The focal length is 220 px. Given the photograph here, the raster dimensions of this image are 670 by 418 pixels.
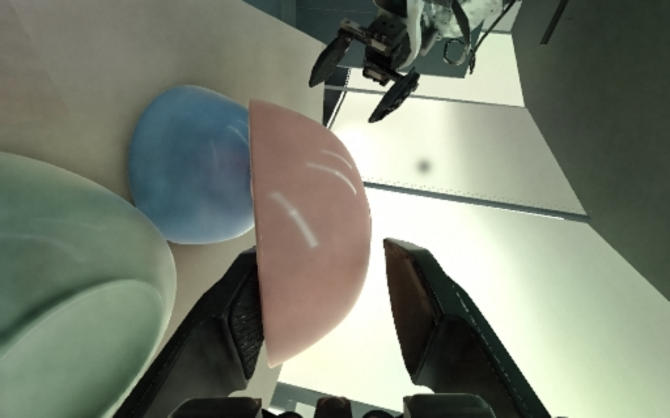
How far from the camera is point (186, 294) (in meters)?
0.198

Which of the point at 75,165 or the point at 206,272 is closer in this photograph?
the point at 75,165

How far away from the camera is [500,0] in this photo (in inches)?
10.06

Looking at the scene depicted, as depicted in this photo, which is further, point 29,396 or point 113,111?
point 113,111

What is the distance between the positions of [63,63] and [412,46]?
0.961 ft

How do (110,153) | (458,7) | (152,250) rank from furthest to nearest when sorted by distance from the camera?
(458,7), (110,153), (152,250)

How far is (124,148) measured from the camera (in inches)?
5.04

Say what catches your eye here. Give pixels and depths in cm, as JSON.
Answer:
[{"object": "pink bowl", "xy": [323, 186], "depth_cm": 7.5}]

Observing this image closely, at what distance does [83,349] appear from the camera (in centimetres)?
7.3

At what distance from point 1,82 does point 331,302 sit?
150 mm

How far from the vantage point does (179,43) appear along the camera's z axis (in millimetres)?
151

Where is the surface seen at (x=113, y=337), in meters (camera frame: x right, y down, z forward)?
(-0.085, 0.049, 0.083)

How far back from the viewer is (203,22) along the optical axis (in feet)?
0.551

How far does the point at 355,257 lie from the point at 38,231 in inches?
3.90

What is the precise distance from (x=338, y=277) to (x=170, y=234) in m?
0.144

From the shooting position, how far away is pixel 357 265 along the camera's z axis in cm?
8.4

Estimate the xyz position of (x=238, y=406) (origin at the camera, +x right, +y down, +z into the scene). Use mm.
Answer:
(-10, 21, 23)

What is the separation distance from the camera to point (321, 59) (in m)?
0.247
